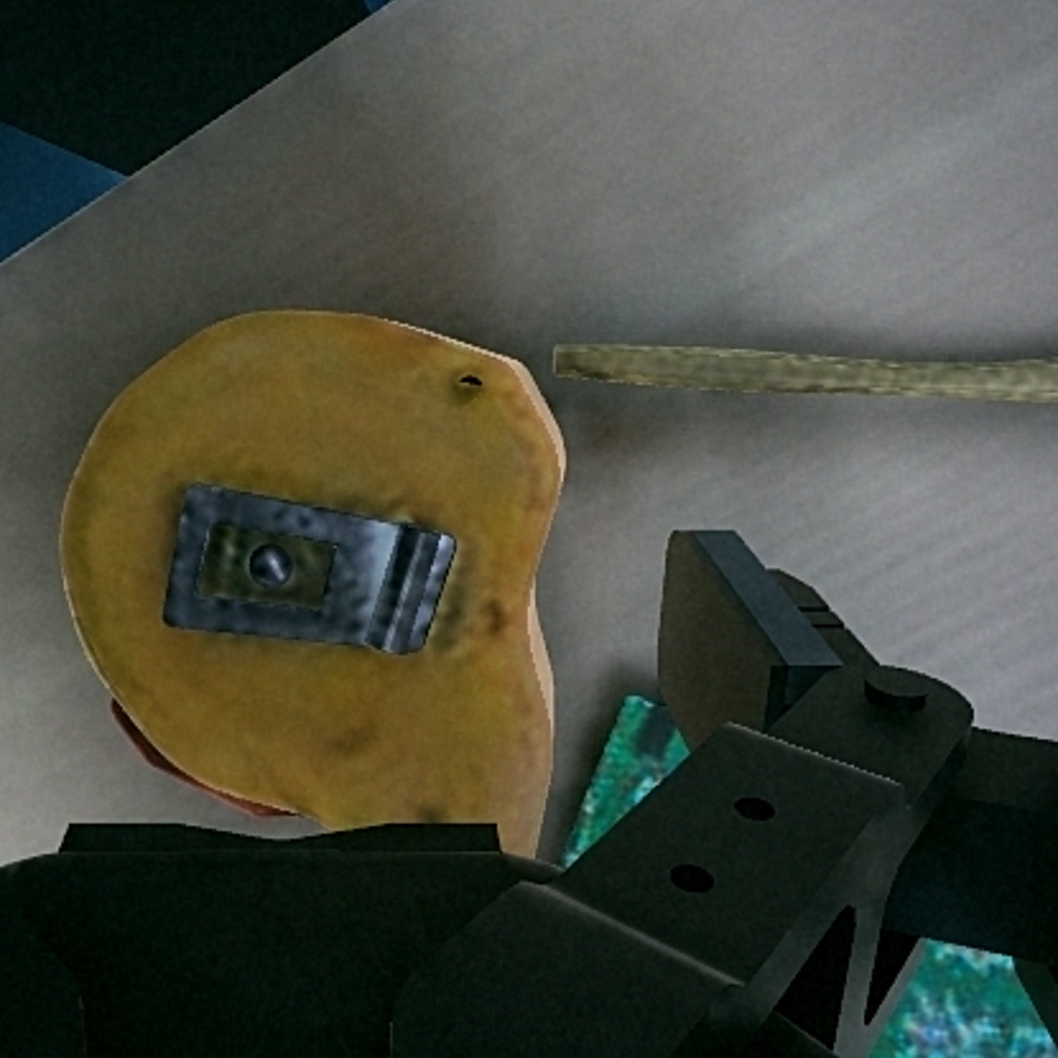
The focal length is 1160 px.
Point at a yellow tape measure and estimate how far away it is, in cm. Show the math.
Position in the image: (355, 511)
Endpoints: (282, 818), (353, 313)
Span in the image = √((353 − 282)² + (818 − 313)²) = 510 px
Actual span ≈ 6.6 cm
Depth = focal length × actual span / span in the image = 1160 × 6.6 / 510 = 15.0 cm
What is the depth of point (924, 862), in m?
0.095
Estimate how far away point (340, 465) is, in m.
0.144
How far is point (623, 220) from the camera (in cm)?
17.0
